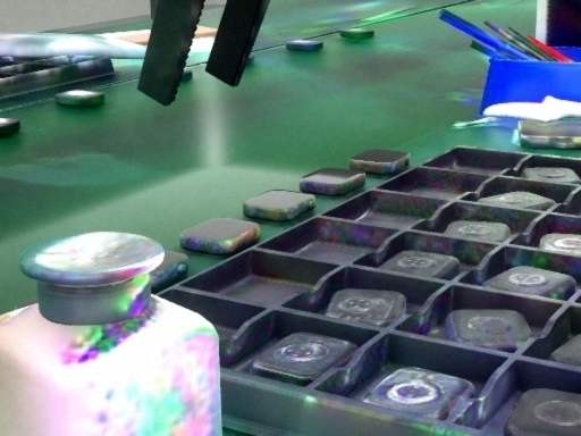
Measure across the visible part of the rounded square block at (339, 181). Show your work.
Real size ≈ 5.1 cm
Edges: (299, 181), (365, 181)
Size in pixels = 365 − 299 = 66 px
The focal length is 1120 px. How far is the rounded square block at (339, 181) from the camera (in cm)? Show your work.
Depth = focal length × real size / size in pixels = 1120 × 5.1 / 66 = 86.5 cm
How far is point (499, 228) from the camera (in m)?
0.700
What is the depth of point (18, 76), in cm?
128.5
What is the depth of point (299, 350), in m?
0.518
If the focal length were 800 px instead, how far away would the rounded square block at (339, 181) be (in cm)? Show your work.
Depth = focal length × real size / size in pixels = 800 × 5.1 / 66 = 61.8 cm
